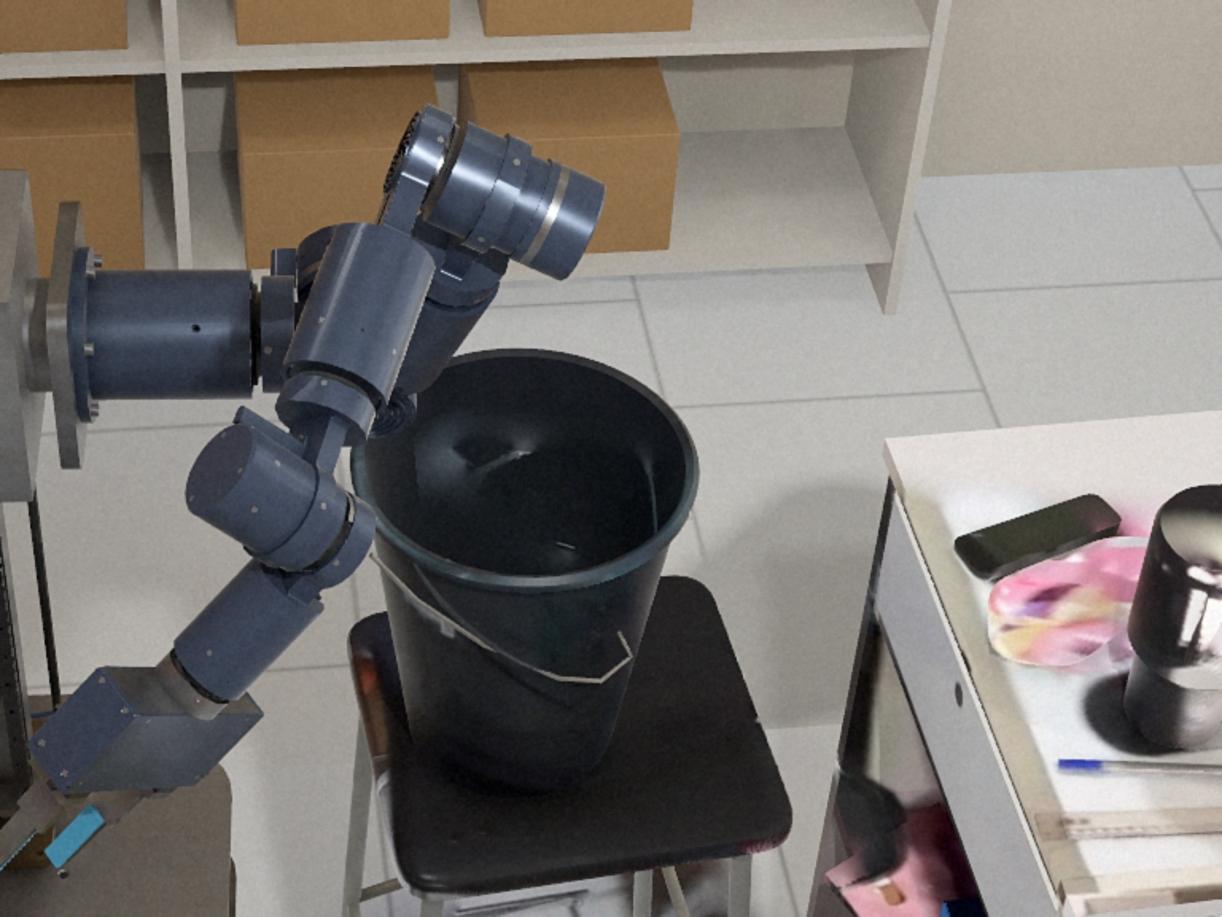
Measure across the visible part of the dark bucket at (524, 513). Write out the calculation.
Actual span ≈ 39.7 cm
Edge pixels: (422, 757), (565, 353)
Apparent span = sqrt((565 - 422)^2 + (757 - 353)^2) = 429 px
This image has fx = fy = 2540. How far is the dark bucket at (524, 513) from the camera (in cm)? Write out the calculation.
Depth = focal length * actual span / apparent span = 2540 * 39.7 / 429 = 235.1 cm
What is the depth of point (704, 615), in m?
2.541
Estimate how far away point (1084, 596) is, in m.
2.128
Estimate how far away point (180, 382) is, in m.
1.968
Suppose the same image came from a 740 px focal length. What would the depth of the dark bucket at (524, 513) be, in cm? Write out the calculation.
Depth = focal length * actual span / apparent span = 740 * 39.7 / 429 = 68.5 cm
